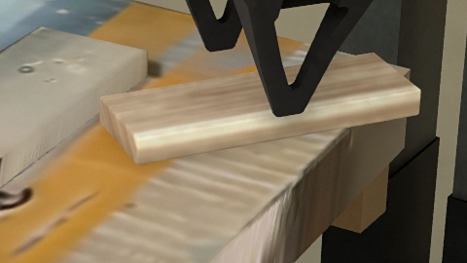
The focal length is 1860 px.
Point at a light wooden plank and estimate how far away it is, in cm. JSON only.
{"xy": [353, 88], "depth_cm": 89.6}
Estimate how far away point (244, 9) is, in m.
0.808
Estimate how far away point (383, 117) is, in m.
0.893
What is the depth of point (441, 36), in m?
1.316
